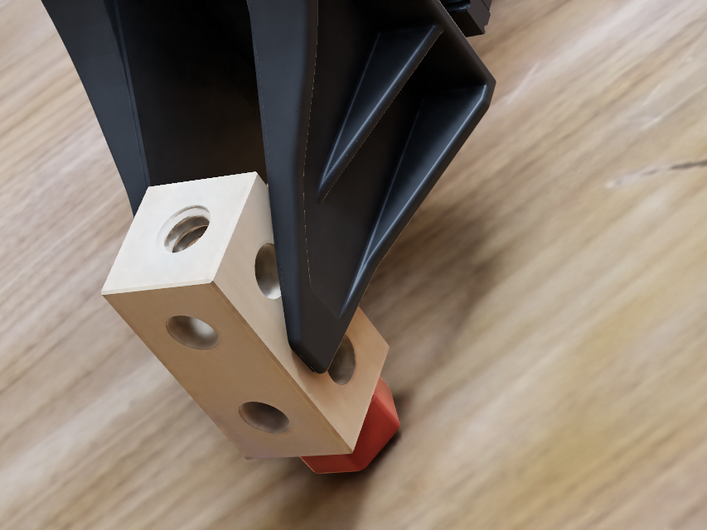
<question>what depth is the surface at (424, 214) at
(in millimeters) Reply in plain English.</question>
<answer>Looks like 535 mm.</answer>
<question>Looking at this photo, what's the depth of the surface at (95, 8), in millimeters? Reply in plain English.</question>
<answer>Estimated at 473 mm.</answer>
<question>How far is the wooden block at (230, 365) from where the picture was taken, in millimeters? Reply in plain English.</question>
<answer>463 mm, roughly.</answer>
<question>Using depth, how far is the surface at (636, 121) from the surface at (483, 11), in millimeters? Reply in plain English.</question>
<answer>Around 49 mm.</answer>
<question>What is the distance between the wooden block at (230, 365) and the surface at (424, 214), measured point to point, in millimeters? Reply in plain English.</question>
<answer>91 mm</answer>
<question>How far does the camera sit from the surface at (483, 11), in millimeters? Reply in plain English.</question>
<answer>Roughly 496 mm.</answer>
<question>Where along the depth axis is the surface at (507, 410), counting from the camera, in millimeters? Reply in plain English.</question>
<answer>The surface at (507, 410) sits about 483 mm away.</answer>
